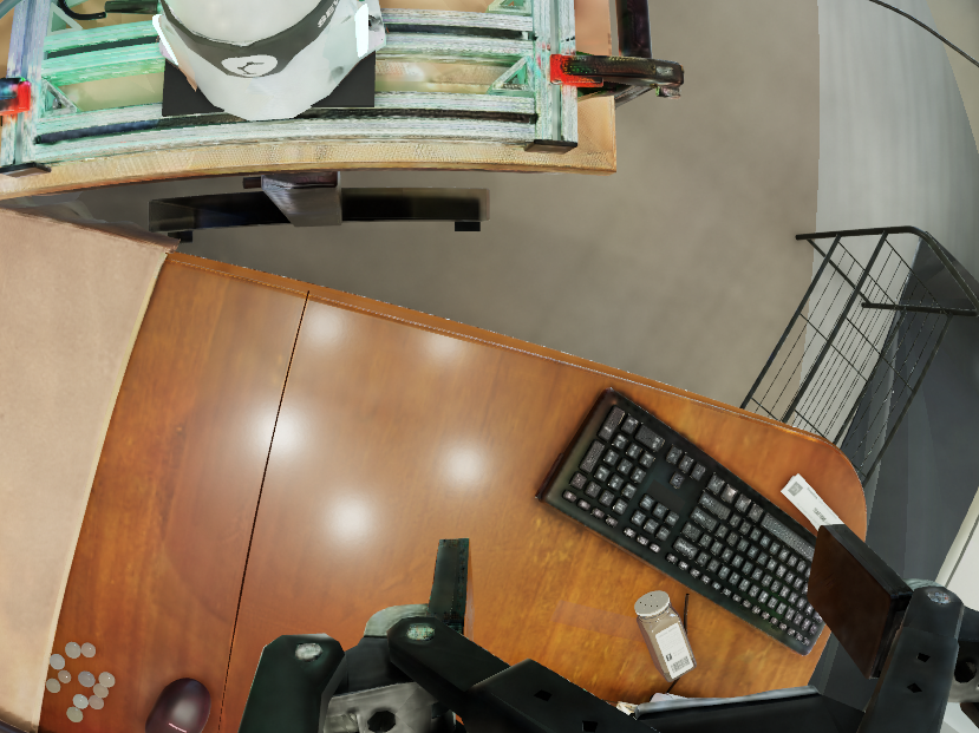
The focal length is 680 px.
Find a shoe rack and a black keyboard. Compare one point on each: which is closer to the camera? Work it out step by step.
Shoe rack: at (977, 312), depth ≈ 116.6 cm
Black keyboard: at (771, 554), depth ≈ 75.1 cm
Compare the depths: 75.1 < 116.6
Answer: black keyboard
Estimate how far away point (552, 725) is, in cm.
8.2
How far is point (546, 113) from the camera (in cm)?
51.4
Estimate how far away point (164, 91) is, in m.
0.456
